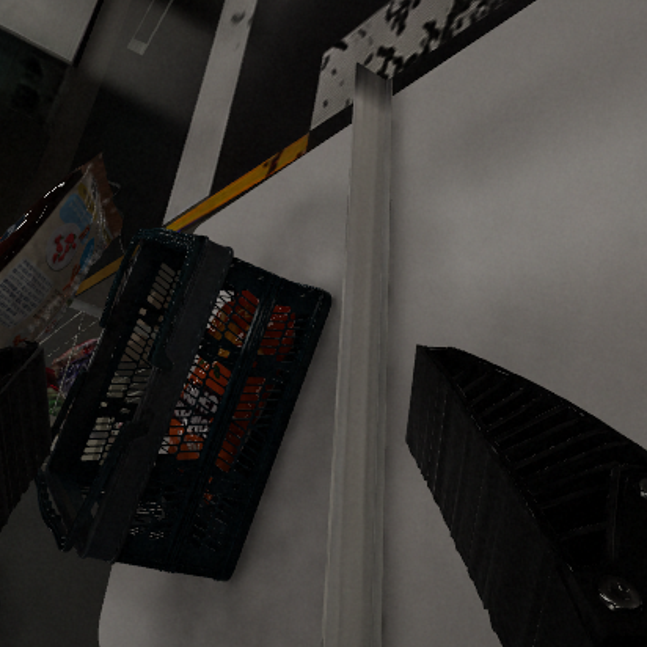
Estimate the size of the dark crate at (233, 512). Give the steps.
Physical size ≈ 29.6 cm
Edge pixels: (119, 563), (233, 251)
Size in pixels = sqrt((233 - 119)^2 + (563 - 251)^2) = 332 px
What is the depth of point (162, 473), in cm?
59.4
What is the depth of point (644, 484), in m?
0.101
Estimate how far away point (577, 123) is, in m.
0.487
